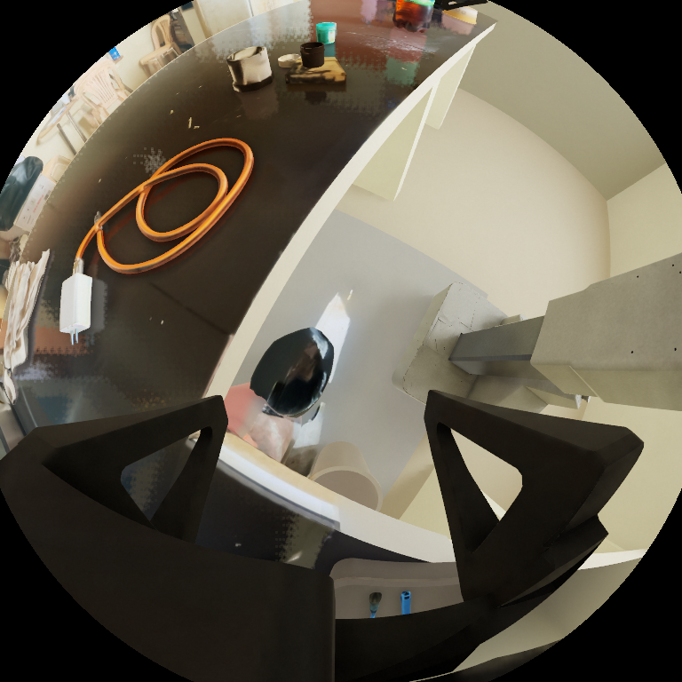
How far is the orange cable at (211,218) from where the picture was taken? 19.2 centimeters
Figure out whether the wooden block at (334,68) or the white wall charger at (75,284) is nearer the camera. the white wall charger
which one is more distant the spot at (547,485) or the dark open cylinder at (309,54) the dark open cylinder at (309,54)
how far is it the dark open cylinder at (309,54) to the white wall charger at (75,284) 40.1 centimeters
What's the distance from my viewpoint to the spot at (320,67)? 20.5 centimeters
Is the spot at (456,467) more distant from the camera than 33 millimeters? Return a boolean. true
